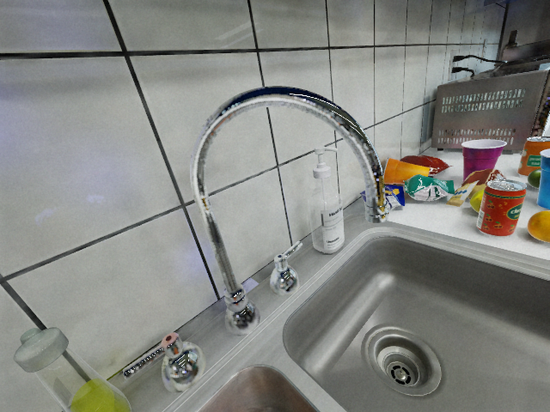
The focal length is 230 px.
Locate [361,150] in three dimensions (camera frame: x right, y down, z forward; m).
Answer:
(0.077, -0.050, 0.206)

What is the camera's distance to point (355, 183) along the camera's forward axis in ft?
2.253

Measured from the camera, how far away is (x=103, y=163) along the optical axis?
11.01 inches

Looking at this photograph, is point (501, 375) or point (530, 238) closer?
point (501, 375)

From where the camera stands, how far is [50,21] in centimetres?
22.8

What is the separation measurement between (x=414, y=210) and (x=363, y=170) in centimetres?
48.2

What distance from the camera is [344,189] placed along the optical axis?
65.2 cm

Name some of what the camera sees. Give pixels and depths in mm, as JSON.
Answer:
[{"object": "faucet handle", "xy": [282, 263], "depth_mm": 406}, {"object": "clear pump bottle", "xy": [332, 233], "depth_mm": 474}, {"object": "red drink can", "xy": [511, 193], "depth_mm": 417}, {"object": "faucet spout", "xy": [257, 97], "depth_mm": 210}, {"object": "dish soap bottle", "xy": [78, 396], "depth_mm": 224}, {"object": "green snack bag", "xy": [441, 187], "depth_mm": 602}]

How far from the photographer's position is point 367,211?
0.233 metres

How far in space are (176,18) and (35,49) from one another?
15.8 cm

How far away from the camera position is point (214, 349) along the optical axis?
1.130 feet

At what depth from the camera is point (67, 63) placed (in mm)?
242

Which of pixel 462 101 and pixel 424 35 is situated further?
pixel 462 101

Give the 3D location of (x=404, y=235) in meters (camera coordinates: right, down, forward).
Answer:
(0.295, 0.068, 0.525)

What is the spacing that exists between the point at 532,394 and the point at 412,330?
161mm

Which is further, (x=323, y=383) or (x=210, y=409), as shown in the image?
(x=323, y=383)

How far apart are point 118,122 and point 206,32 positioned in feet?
0.586

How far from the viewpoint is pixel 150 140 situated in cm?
30.8
